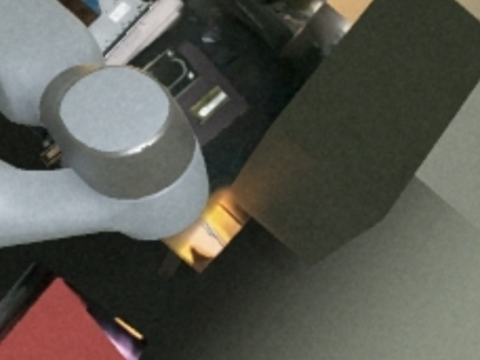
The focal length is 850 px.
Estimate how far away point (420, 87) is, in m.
1.051
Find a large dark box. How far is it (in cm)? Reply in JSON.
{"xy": [331, 186], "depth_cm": 100.9}
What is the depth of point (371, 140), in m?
1.012
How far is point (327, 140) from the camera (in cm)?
99.7
